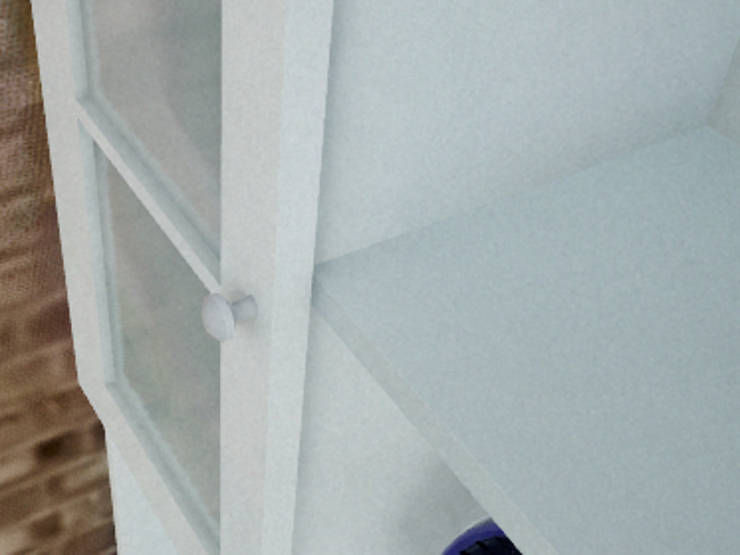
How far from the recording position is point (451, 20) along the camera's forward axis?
0.443m

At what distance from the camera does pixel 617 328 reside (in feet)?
1.553

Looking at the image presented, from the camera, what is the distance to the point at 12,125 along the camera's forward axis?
0.847 m

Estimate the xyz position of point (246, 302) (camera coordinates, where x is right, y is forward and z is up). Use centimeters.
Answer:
(-5.4, 48.8, -1.1)

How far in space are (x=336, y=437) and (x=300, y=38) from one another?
0.252m

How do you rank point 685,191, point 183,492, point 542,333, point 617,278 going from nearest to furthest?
1. point 542,333
2. point 617,278
3. point 685,191
4. point 183,492

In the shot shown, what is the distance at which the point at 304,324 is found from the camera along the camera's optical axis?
495mm

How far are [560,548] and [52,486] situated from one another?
0.865 meters

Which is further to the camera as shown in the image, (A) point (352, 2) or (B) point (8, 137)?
(B) point (8, 137)

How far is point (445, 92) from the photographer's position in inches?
18.36

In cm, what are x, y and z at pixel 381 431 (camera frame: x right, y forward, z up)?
(0.6, 60.4, -8.3)

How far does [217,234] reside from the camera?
0.527 metres

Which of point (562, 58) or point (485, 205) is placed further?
point (485, 205)

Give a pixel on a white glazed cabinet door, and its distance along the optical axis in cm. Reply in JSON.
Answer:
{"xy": [173, 228], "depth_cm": 55.4}

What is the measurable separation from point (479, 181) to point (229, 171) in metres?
0.119

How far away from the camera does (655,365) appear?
1.505ft

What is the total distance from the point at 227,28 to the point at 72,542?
93.2 centimetres

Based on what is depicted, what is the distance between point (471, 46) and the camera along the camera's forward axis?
1.504ft
